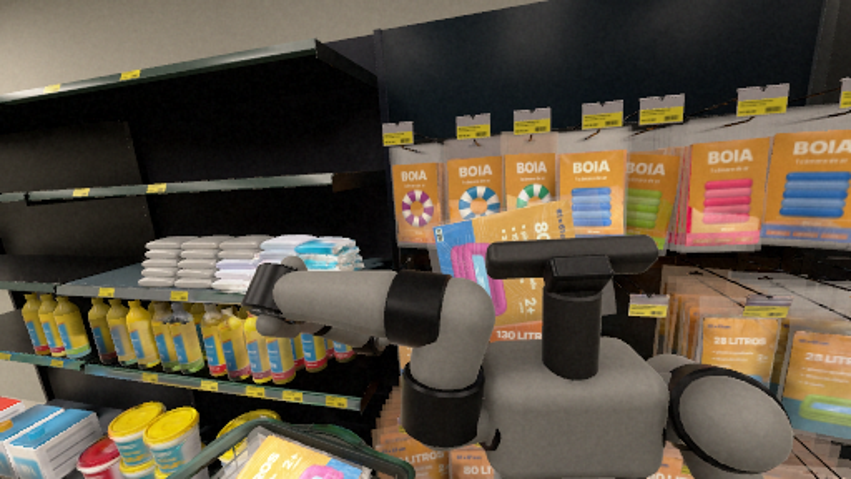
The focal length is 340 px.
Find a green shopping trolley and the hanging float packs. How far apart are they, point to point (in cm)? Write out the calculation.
Green shopping trolley: pixel (351, 441), depth ≈ 82.5 cm
Hanging float packs: pixel (725, 155), depth ≈ 75.2 cm
Offset in the image plane ≈ 109.0 cm
Depth offset = 82.5 - 75.2 = 7.3 cm
Total distance = sqrt(offset in the image plane^2 + depth offset^2) = sqrt(109.0^2 + 7.3^2) = 109.2 cm
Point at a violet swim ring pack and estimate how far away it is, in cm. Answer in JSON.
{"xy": [424, 185], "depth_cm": 98.6}
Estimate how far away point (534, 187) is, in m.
0.859
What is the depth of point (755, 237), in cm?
77.9
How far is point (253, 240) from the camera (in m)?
1.153
